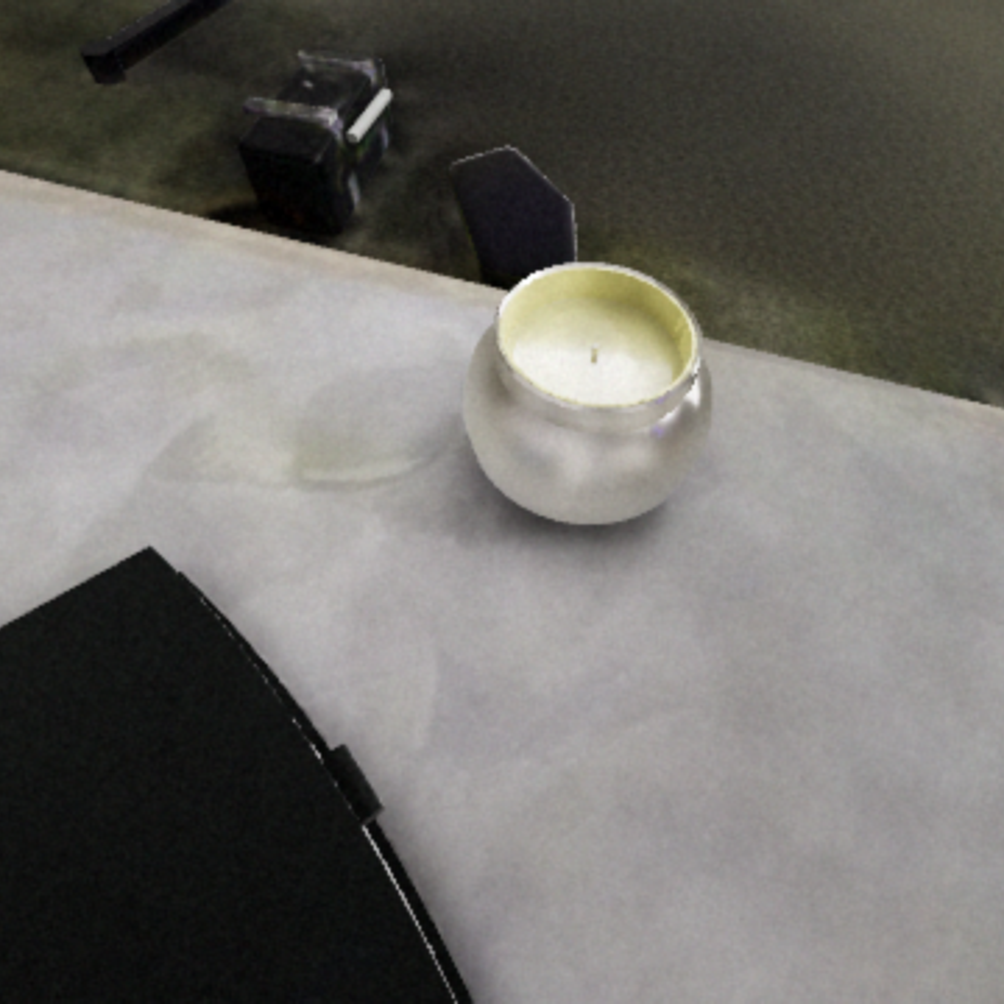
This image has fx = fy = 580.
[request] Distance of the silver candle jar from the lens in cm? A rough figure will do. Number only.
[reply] 17
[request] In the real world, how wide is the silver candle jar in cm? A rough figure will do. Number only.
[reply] 8
